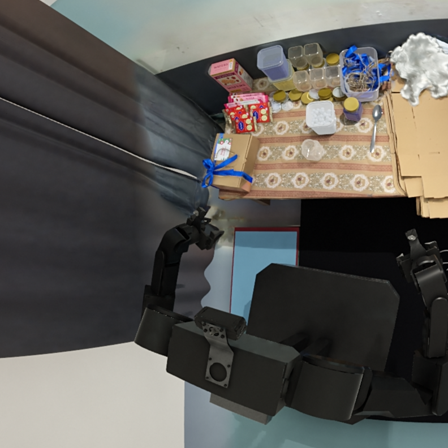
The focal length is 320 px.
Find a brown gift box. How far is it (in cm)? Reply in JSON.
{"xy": [229, 164], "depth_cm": 129.8}
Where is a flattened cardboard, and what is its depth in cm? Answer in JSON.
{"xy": [430, 136], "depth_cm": 103.2}
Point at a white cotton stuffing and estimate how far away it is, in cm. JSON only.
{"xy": [428, 66], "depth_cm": 98.0}
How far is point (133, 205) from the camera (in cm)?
125.6
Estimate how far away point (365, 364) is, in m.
1.103
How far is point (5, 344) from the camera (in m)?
0.720
